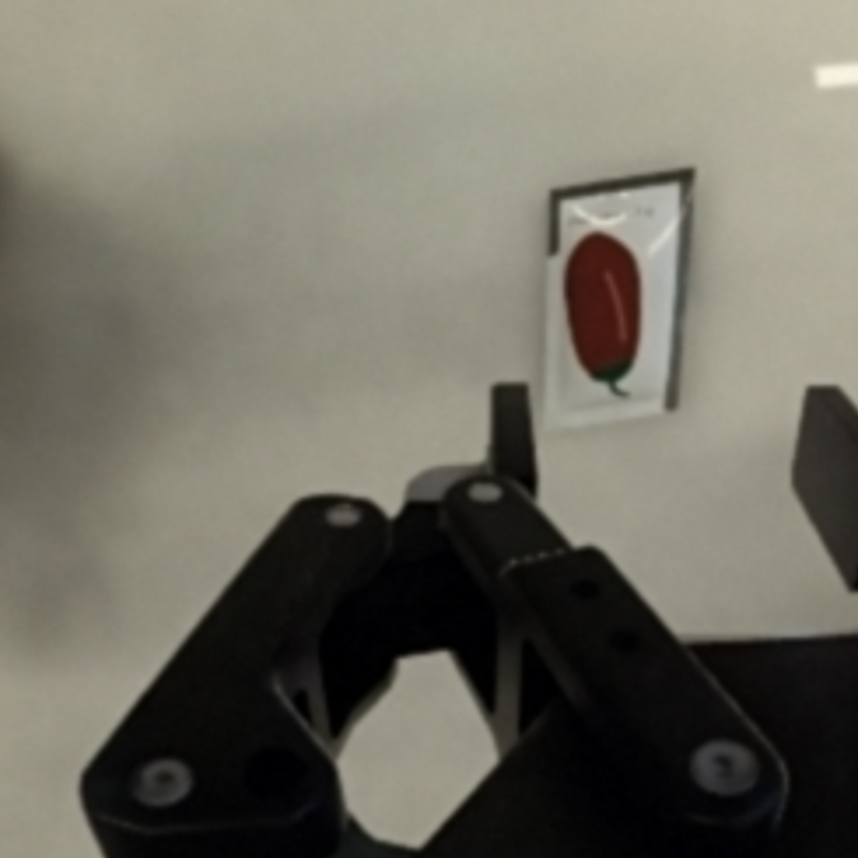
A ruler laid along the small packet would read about 6 centimeters.
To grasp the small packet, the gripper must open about 3 centimeters.
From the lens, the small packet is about 22 centimeters away.
